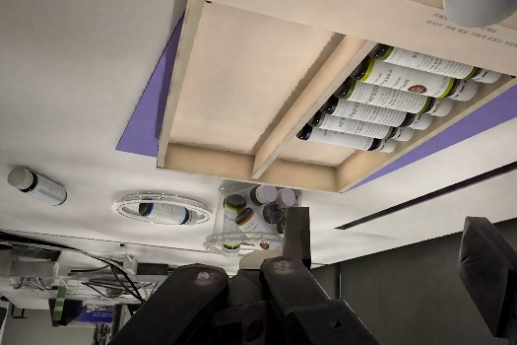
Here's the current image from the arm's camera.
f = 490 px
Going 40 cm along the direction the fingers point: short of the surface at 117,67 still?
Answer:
No
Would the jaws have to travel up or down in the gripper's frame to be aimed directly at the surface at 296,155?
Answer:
down
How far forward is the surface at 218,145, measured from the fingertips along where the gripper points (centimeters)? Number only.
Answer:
27.9
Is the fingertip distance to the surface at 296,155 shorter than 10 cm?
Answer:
No
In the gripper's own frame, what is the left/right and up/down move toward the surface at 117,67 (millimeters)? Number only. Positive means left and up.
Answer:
(150, 33)
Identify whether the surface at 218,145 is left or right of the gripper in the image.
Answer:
left
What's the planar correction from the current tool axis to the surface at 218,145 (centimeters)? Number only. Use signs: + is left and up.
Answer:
(10.2, -4.9)
